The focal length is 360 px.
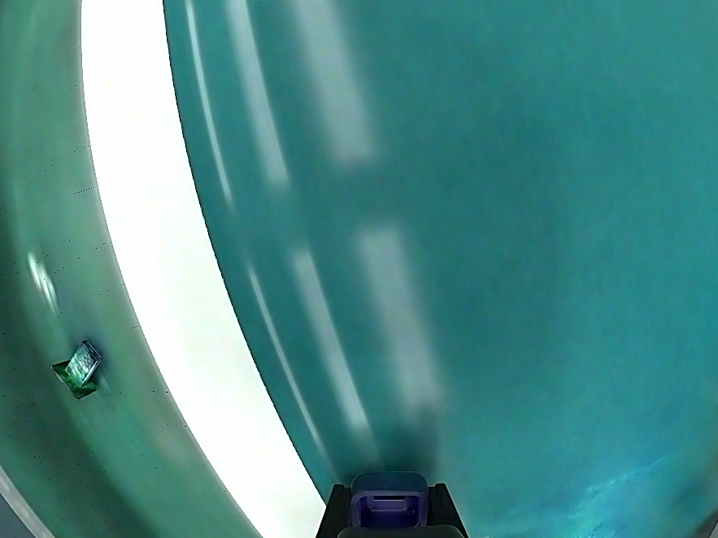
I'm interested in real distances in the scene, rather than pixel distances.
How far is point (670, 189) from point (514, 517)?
0.596 feet

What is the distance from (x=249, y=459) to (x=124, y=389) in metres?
0.075

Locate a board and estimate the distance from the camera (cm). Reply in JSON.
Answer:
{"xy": [80, 378], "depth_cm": 13.9}

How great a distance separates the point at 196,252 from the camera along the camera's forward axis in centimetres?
12.4

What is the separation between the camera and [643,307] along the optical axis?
12.1 centimetres

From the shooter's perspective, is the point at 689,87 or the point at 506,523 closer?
the point at 689,87

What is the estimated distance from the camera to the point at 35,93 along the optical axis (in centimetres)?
12.0

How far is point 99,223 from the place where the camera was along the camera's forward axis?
0.133 m

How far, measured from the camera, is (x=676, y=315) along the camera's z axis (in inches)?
4.77

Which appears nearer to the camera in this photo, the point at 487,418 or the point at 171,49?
the point at 171,49

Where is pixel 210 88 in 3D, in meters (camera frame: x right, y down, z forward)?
(-0.054, -0.064, 0.110)

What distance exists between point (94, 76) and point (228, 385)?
14.5 centimetres

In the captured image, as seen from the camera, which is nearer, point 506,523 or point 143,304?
point 143,304

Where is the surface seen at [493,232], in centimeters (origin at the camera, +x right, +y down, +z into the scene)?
(4.7, -1.3, 11.9)

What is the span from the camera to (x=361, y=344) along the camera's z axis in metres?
0.132

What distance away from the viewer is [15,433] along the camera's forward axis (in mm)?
179

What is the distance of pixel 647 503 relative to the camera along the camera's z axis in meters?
0.150

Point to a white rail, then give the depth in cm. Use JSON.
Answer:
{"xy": [137, 221], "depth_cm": 12.3}
